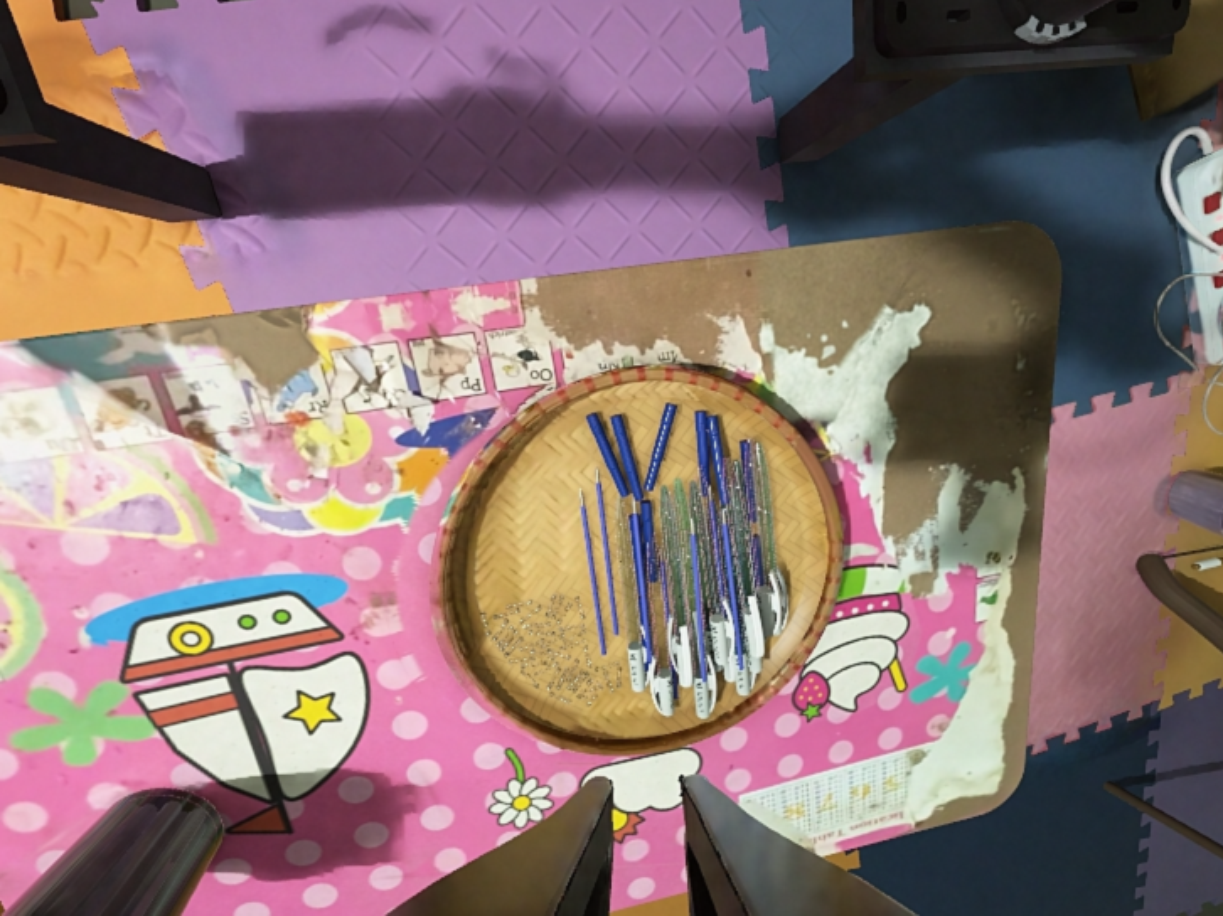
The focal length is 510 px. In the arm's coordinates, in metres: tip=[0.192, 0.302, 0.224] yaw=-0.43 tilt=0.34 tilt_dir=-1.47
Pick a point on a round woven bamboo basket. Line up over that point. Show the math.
Round woven bamboo basket: at (538, 553)
Spot straight below the gripper: (587, 483)
Error right in the image ≈ -0.032 m
Error up in the image ≈ -0.045 m
Image right, in the arm's axes = (cos(yaw), sin(yaw)) = (cos(-0.43), sin(-0.43)) = (0.909, -0.417)
Image up, in the arm's axes = (-sin(yaw), cos(yaw)) = (0.417, 0.909)
Move = error right * image right + error up * image up = -0.032 * (0.909, -0.417) + (-0.045) * (0.417, 0.909) = (-0.048, -0.028) m
New position = tip + move = (0.192, 0.302) + (-0.048, -0.028) = (0.144, 0.274) m
Distance to move = sqrt((-0.048)^2 + (-0.028)^2) = 0.056 m
Already lined up (within 0.02 m)? 0.056 >= 0.02, so no
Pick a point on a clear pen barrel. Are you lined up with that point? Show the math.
Clear pen barrel: at (681, 622)
Spot straight below the gripper: (587, 483)
Error right in the image ≈ 0.058 m
Error up in the image ≈ -0.093 m
Image right, in the arm's axes = (cos(yaw), sin(yaw)) = (cos(-0.43), sin(-0.43)) = (0.909, -0.417)
Image up, in the arm's axes = (-sin(yaw), cos(yaw)) = (0.417, 0.909)
Move = error right * image right + error up * image up = 0.058 * (0.909, -0.417) + (-0.093) * (0.417, 0.909) = (0.014, -0.109) m
New position = tip + move = (0.192, 0.302) + (0.014, -0.109) = (0.206, 0.193) m
Distance to move = sqrt(0.014^2 + (-0.109)^2) = 0.110 m
Lined up (within 0.02 m)? 0.110 >= 0.02, so no
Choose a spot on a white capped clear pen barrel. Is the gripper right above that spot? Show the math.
White capped clear pen barrel: at (743, 581)
Spot straight below the gripper: (587, 483)
Error right in the image ≈ 0.097 m
Error up in the image ≈ -0.063 m
Image right, in the arm's axes = (cos(yaw), sin(yaw)) = (cos(-0.43), sin(-0.43)) = (0.909, -0.417)
Image up, in the arm's axes = (-sin(yaw), cos(yaw)) = (0.417, 0.909)
Move = error right * image right + error up * image up = 0.097 * (0.909, -0.417) + (-0.063) * (0.417, 0.909) = (0.062, -0.098) m
New position = tip + move = (0.192, 0.302) + (0.062, -0.098) = (0.254, 0.204) m
Distance to move = sqrt(0.062^2 + (-0.098)^2) = 0.116 m
Lined up (within 0.02 m)? 0.116 >= 0.02, so no
